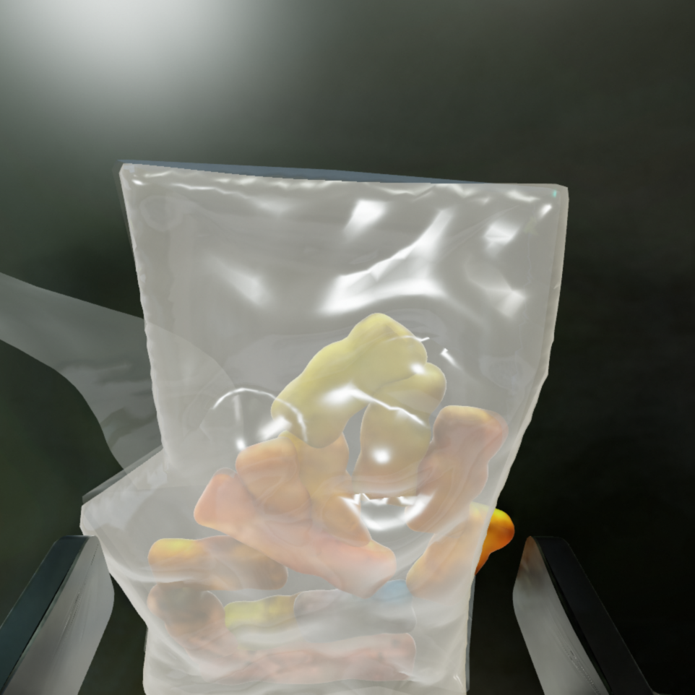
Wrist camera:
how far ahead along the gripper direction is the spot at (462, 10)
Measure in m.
0.005 m

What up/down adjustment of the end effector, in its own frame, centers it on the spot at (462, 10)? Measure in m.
up 0.100 m

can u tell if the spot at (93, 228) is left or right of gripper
left

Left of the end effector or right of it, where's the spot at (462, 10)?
right

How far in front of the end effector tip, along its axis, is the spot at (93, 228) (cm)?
0.5 cm

